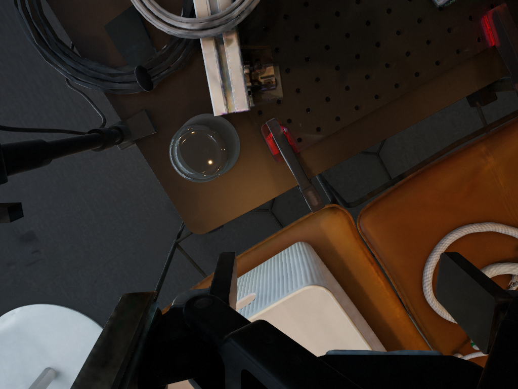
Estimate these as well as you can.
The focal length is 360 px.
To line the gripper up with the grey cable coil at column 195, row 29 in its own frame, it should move 0.099 m to the left and 0.135 m up.
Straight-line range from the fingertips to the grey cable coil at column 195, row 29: 0.285 m.
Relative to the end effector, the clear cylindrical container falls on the left.
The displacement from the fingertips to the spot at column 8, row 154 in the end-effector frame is 0.188 m to the left, 0.037 m up and 0.066 m forward.
